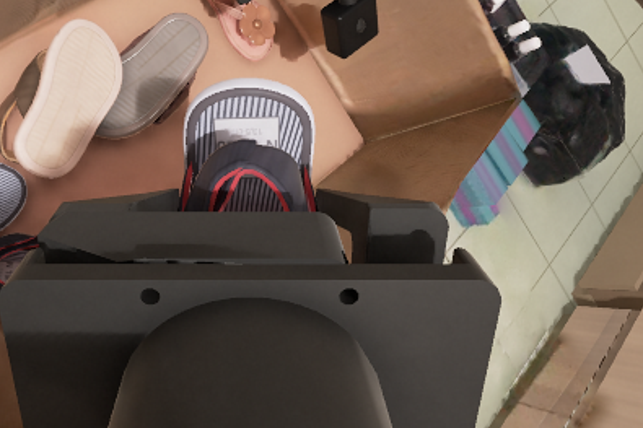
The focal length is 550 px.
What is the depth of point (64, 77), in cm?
43.6
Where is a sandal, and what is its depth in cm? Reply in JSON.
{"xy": [57, 108], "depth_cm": 43.3}
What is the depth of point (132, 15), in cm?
52.4
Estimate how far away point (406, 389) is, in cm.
12.0
